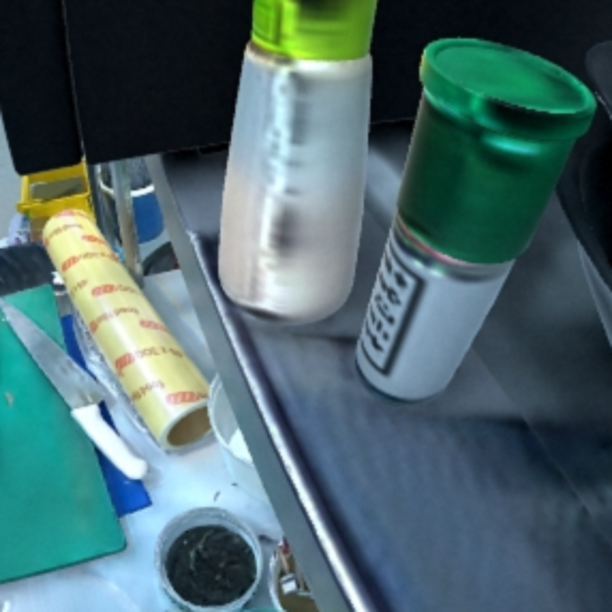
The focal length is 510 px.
Calculate the distance from the lime-green-capped bottle @ [285, 283] to the chef knife @ [95, 424].

~60.7 centimetres

Please tell me the depth of the chef knife @ [95, 424] as seen from the camera.

~64.3 centimetres

How far does the spot at [422, 296] lie from the point of view of this shot?

~9.7 centimetres

Which is more close to camera, the plastic wrap roll @ [131, 366] or the lime-green-capped bottle @ [285, 283]?

the lime-green-capped bottle

Is the camera closer to the spot at [488, 189] than to the green cutting board @ [43, 469]? (yes/no)

yes

